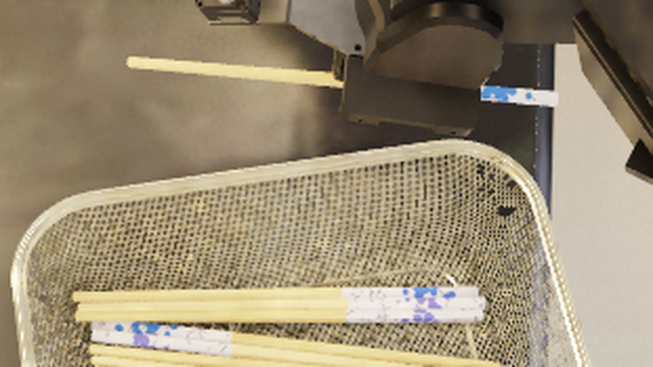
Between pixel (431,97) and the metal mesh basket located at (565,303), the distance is 17.3 cm.
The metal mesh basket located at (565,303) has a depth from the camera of 93.9 cm.
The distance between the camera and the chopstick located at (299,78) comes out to 92.9 cm.
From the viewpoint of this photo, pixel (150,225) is 98.3 cm away.
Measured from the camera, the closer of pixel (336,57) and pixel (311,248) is pixel (336,57).
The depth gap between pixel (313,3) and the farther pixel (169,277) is 17.8 cm.
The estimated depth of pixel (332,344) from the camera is 98.2 cm.
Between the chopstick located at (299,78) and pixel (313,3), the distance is 11.0 cm.
